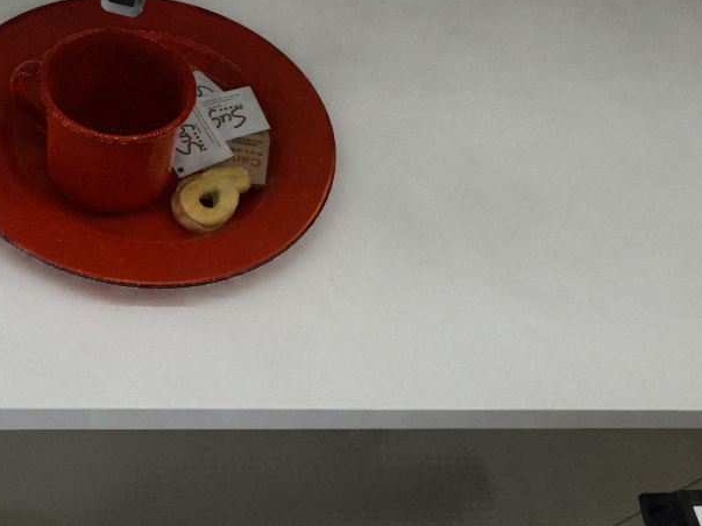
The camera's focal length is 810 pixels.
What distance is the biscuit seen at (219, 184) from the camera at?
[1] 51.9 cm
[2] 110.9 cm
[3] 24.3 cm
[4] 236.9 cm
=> 1
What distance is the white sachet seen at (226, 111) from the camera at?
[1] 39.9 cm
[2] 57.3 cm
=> 2
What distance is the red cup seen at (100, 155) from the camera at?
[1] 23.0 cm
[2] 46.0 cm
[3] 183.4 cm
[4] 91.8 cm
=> 2
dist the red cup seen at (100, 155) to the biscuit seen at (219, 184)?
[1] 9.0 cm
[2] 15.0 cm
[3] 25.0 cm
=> 1
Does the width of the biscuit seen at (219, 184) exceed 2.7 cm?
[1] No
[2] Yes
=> 2
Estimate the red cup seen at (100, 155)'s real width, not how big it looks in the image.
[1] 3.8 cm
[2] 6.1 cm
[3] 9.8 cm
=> 3
